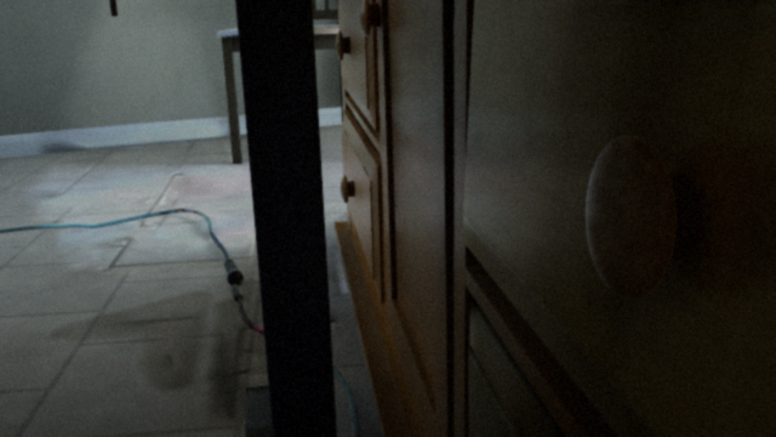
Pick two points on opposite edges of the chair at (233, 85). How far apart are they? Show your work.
Real size ≈ 39.9 cm
Edge pixels: (226, 29), (241, 142)
Size in the image = √((241 - 226)² + (142 - 29)²) = 114 px
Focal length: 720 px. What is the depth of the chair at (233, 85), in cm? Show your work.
Distance from the camera = focal length · real size / size in the image = 720 · 39.9 / 114 = 252.0 cm
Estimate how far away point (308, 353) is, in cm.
42.1
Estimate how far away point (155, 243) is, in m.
1.741
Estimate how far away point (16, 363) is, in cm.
115.8
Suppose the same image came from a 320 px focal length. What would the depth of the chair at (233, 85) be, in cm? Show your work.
Distance from the camera = focal length · real size / size in the image = 320 · 39.9 / 114 = 112.0 cm
